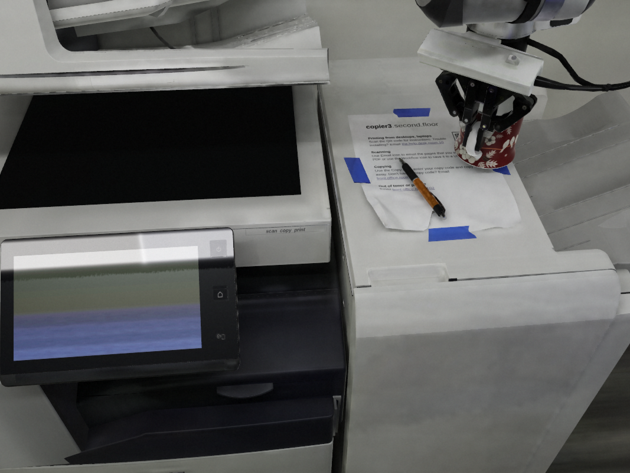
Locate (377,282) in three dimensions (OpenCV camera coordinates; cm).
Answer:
(8.2, 6.0, 79.9)

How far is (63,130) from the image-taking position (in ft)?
3.16

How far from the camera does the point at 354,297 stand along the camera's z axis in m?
0.77

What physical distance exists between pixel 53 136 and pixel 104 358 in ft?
1.32

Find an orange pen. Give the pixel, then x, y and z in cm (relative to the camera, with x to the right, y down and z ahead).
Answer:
(422, 190), at (15.5, -6.6, 87.9)

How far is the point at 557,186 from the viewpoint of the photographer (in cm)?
100.8

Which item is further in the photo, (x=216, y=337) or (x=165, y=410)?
(x=165, y=410)

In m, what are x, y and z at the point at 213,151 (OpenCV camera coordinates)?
(-0.155, -0.130, 0.930)

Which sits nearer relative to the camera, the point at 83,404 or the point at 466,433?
the point at 83,404

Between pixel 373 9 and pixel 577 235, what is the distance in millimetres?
653

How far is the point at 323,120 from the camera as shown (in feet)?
3.46

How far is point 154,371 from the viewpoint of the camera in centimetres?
73.4

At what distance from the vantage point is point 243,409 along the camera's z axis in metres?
0.93

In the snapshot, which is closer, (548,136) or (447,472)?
(548,136)

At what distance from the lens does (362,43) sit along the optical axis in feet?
4.38

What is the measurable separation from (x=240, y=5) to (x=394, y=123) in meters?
0.33

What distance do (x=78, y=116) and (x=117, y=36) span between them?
0.16 metres

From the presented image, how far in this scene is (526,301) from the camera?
781 millimetres
